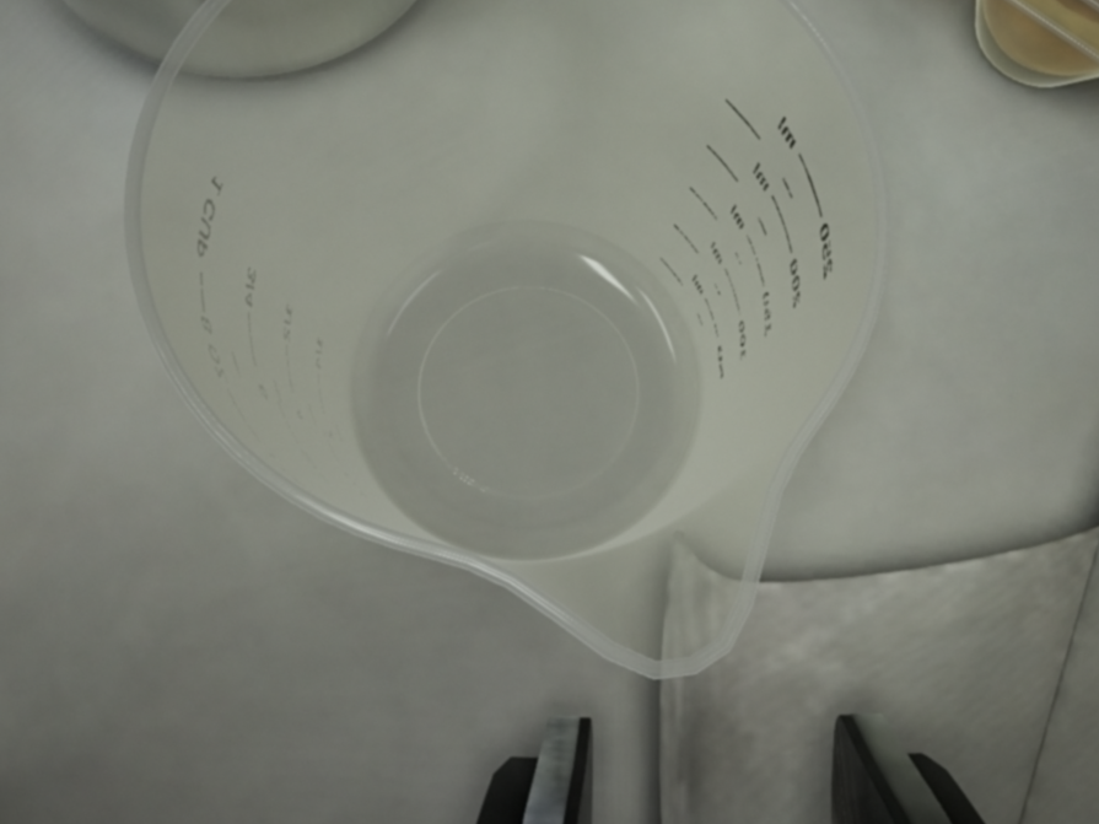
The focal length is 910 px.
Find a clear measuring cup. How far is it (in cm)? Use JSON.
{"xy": [564, 301], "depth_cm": 18.5}
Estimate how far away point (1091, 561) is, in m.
0.176
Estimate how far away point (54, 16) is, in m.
0.195
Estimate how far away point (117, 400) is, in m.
0.173
